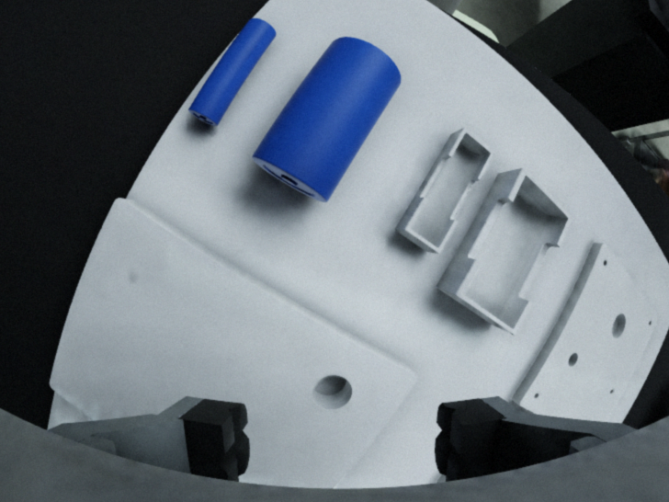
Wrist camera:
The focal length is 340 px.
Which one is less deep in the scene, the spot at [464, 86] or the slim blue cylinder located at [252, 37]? The slim blue cylinder located at [252, 37].
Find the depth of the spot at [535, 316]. Roughly 15.9 cm.
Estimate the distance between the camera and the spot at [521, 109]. Roughly 15.0 cm.
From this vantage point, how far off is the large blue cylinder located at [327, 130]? Roughly 10.6 cm.
